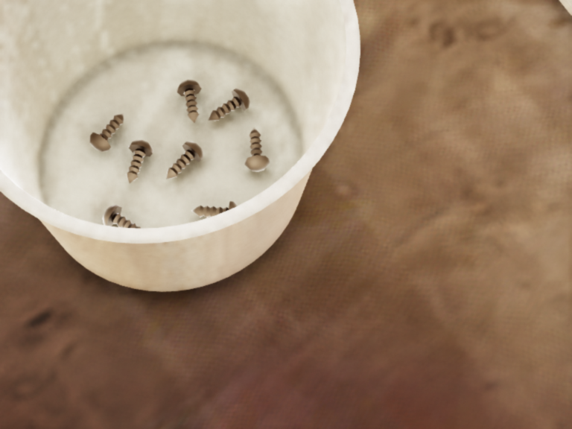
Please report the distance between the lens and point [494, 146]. 618 mm
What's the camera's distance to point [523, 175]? 614 mm
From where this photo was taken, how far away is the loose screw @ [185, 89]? 617 mm
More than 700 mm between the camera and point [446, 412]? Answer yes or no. no
